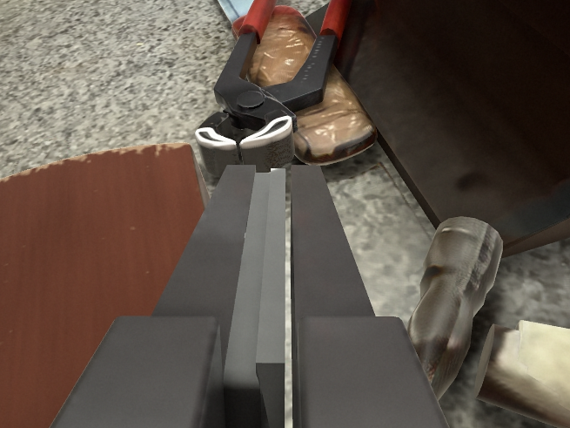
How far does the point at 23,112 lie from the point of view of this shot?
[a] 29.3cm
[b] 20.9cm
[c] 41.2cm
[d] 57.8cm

a

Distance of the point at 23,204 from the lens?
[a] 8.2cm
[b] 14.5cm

b

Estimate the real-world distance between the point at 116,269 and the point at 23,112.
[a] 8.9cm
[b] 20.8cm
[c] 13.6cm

b

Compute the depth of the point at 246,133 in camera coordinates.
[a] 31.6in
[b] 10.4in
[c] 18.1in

b

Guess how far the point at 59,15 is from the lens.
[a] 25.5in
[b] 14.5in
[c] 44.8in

b

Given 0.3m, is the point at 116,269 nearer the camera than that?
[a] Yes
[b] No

a

